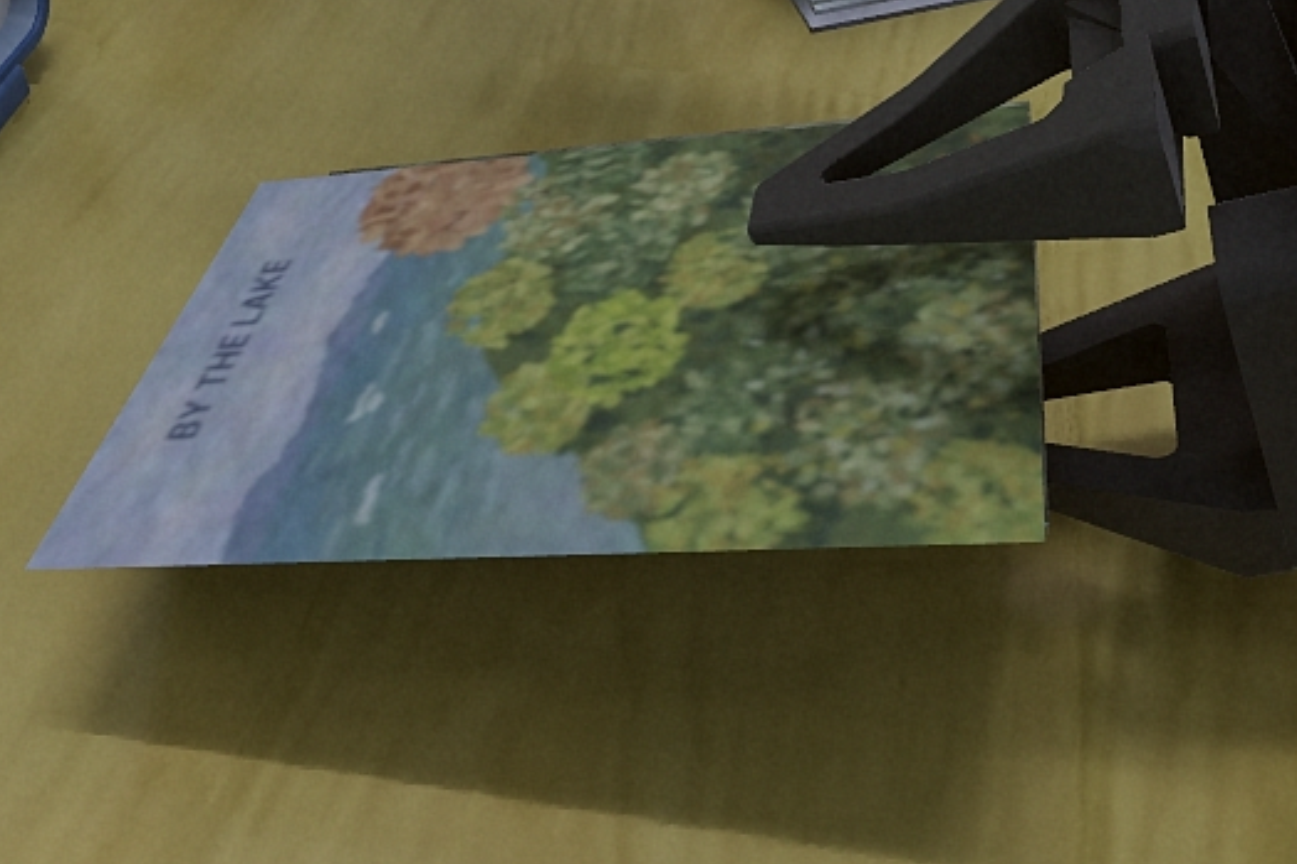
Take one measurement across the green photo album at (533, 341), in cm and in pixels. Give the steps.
Actual size ≈ 17.6 cm
Opposite edges: (156, 352), (1039, 328)
Apparent size = √((1039 - 156)² + (352 - 328)²) = 883 px
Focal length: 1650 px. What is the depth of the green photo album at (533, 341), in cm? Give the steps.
Depth = focal length · actual size / apparent size = 1650 · 17.6 / 883 = 32.9 cm
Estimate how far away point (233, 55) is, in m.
0.478
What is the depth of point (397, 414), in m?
0.307
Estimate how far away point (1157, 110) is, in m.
0.234
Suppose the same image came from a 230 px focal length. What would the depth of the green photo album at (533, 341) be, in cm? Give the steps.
Depth = focal length · actual size / apparent size = 230 · 17.6 / 883 = 4.6 cm
